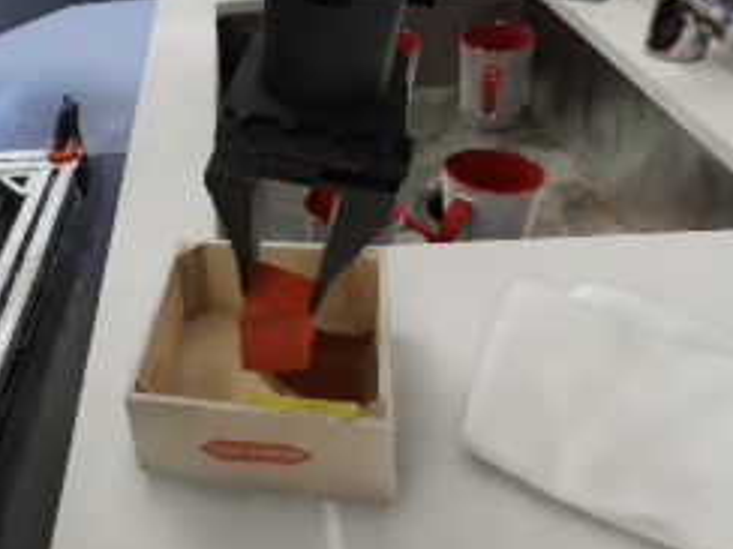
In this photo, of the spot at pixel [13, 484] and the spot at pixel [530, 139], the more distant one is the spot at pixel [530, 139].
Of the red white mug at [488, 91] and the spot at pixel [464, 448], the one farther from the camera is the red white mug at [488, 91].
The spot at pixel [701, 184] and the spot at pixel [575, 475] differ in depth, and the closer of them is the spot at pixel [575, 475].
